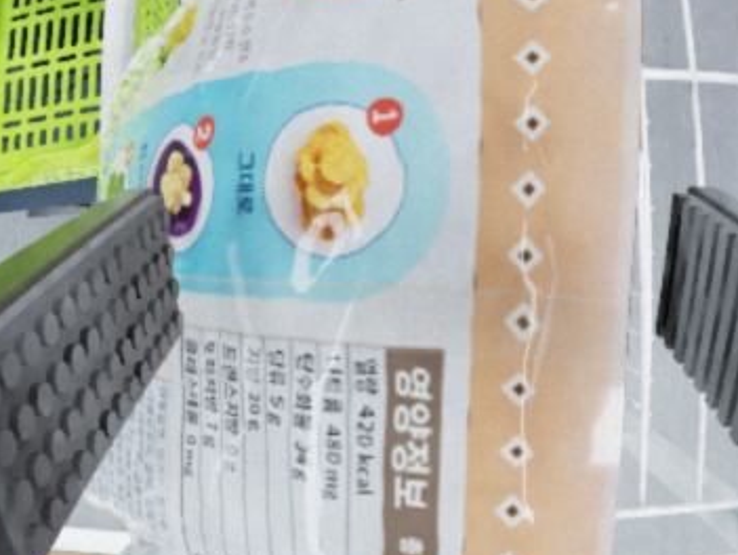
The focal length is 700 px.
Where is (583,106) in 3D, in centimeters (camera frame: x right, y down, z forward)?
(2.7, -2.3, 8.5)

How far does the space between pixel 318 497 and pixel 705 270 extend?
0.213 feet

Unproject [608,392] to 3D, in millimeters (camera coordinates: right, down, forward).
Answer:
(31, 14, 84)

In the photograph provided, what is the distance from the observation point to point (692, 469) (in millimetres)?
313

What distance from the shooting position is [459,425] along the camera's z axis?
9.5 centimetres

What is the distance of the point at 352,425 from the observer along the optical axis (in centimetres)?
10.0

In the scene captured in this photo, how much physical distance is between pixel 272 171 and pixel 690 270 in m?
0.062

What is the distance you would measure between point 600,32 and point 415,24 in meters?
0.026

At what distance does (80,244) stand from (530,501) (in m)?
0.068

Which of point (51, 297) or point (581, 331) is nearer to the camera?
point (51, 297)

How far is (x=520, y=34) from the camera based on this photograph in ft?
0.296

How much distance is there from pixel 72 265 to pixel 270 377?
1.73 inches

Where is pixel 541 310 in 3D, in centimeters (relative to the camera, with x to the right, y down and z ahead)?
(2.3, 0.4, 9.0)

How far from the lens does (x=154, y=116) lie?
0.127 m

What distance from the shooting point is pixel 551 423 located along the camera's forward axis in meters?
0.090

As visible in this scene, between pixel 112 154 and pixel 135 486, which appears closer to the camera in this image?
pixel 135 486

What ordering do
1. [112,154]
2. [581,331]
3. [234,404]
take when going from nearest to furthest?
[581,331] < [234,404] < [112,154]

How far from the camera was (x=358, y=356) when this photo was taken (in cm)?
9.9

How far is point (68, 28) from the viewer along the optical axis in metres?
0.568

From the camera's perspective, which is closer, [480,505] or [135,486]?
[480,505]

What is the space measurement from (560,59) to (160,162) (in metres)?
0.072

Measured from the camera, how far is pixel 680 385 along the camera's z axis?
110.5 cm

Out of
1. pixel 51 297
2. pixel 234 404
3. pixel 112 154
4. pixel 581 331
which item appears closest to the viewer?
pixel 51 297
